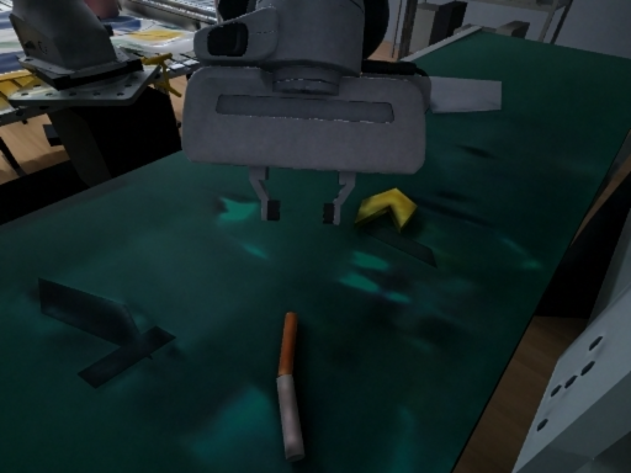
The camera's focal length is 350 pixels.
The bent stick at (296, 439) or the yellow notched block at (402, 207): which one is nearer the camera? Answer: the bent stick
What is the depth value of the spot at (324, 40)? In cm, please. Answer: 24.9 cm
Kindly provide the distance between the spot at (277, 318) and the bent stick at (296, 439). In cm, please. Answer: 11.6 cm
